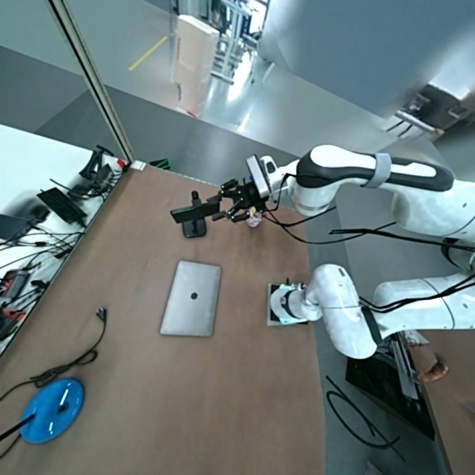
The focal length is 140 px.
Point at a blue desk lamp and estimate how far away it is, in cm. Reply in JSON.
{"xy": [37, 418], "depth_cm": 40.8}
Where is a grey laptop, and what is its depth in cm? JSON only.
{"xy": [188, 293], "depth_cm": 64.5}
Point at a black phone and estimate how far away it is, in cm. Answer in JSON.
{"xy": [187, 216], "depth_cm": 46.1}
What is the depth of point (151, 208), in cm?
77.1
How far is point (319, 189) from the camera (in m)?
0.302
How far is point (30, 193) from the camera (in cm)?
64.9
